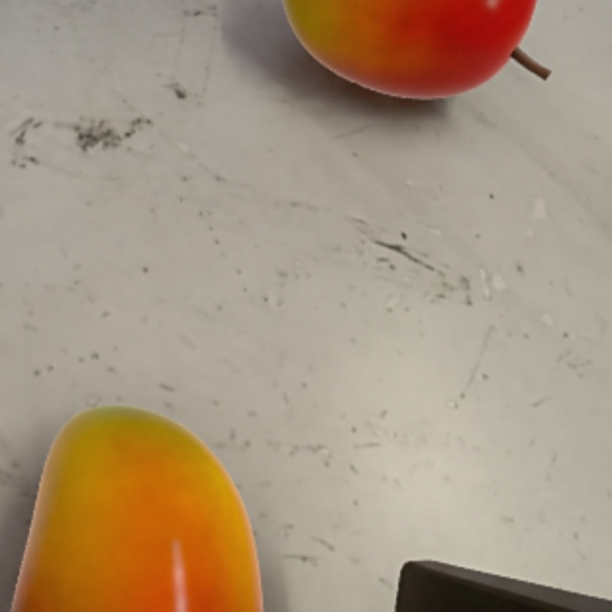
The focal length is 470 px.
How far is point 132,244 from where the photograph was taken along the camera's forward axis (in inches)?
6.03

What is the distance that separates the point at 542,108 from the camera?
9.21 inches

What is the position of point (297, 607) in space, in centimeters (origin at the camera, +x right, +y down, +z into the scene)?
(-0.2, 7.5, 10.2)

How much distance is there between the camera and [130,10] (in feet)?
0.709

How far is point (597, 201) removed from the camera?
0.212m

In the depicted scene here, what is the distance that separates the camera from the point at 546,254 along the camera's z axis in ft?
0.630

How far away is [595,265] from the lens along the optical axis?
19.4 centimetres

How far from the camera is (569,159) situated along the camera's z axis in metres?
0.221

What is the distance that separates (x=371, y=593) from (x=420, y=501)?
2.9 cm

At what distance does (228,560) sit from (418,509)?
75 millimetres

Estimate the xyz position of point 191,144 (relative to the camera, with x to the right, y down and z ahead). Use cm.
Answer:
(-4.5, -4.9, 18.4)

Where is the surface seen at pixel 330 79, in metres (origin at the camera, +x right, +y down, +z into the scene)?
(0.000, -0.072, 0.218)

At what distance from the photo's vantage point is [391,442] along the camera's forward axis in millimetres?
136

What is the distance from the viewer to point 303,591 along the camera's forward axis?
10.5 cm
